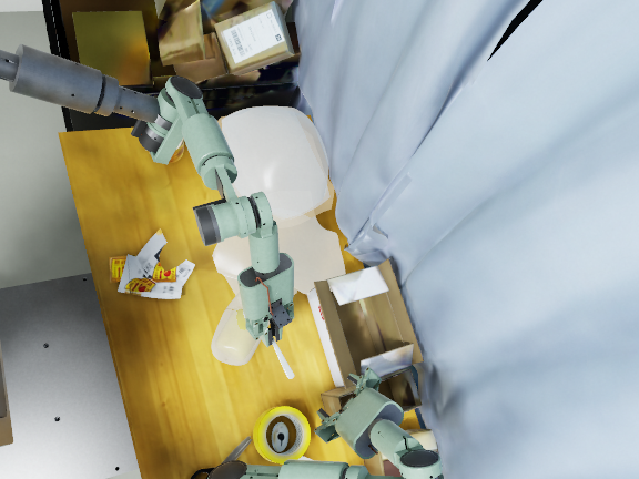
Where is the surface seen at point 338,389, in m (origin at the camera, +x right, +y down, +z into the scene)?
(0.042, 0.327, 1.224)

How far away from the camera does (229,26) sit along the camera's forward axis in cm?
124.6

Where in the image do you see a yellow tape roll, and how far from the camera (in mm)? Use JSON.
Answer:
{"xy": [301, 444], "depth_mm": 1160}

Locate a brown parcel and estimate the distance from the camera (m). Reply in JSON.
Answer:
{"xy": [242, 53], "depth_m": 1.257}

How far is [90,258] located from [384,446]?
73.8 cm

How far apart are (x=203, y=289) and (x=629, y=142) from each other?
89.7 centimetres

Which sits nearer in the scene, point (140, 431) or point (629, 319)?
point (629, 319)

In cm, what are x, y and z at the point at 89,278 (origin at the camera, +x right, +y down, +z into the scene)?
(-62.7, 10.7, 152.2)

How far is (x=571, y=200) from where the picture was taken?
0.658 meters

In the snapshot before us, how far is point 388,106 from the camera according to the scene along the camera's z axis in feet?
3.156

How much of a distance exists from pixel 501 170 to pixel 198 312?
722 mm

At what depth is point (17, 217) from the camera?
186.5 cm

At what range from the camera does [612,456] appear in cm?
70.7

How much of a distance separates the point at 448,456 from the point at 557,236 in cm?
64.9

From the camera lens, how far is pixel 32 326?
1444mm

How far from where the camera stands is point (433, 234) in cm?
104.4

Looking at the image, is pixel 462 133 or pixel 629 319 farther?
pixel 462 133

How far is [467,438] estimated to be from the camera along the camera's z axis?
1059mm

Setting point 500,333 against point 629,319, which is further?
point 500,333

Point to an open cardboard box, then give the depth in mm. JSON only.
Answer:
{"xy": [374, 329], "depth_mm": 1303}
